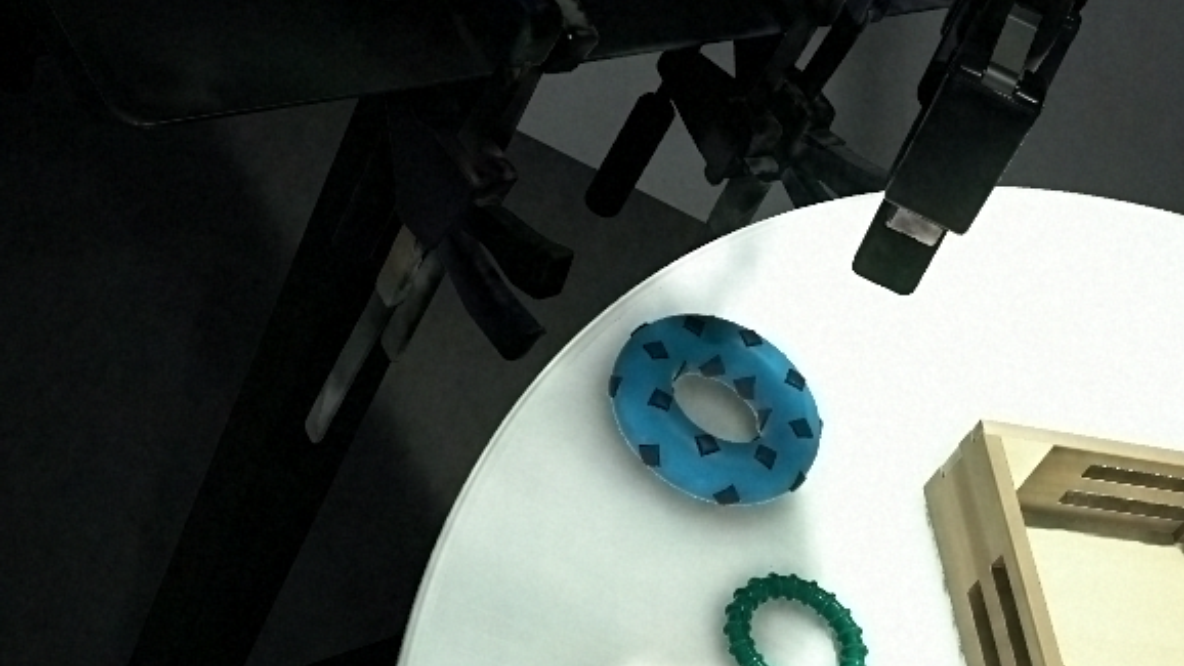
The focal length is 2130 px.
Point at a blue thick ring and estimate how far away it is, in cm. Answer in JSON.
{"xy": [787, 455], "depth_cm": 90.3}
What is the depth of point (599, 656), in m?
0.835
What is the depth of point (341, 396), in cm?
117.2
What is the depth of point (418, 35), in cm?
101.6
